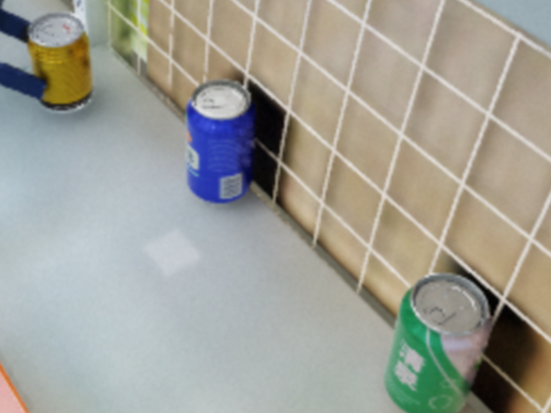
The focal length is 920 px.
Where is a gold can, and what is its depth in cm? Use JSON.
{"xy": [59, 41], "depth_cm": 95.1}
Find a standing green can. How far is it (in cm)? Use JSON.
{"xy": [443, 337], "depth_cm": 65.7}
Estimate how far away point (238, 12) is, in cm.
86.6
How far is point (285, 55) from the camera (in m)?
0.822
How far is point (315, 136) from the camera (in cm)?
82.4
